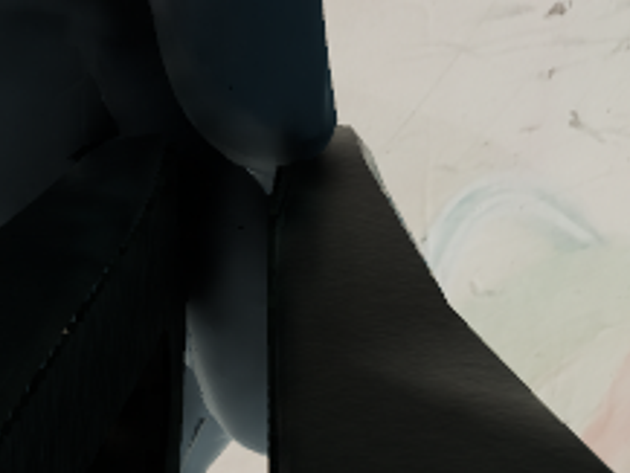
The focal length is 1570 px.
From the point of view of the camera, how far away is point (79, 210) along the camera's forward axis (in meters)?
0.085

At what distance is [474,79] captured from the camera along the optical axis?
42.2 centimetres

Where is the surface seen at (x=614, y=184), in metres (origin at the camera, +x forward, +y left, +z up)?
(0.480, -0.092, 0.016)

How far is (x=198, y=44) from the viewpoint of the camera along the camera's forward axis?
84 millimetres

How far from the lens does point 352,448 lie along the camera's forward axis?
5.8cm

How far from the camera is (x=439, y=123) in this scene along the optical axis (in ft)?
1.390

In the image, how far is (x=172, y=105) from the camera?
9.9 cm

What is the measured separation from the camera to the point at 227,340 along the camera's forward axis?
104 mm

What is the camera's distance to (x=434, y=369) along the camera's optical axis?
0.212ft

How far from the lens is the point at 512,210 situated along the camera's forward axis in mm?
461

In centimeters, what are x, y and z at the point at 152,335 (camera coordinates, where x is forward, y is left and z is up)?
(8.7, 0.9, -0.5)

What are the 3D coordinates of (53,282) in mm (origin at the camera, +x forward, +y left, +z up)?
(74, 12, -2)
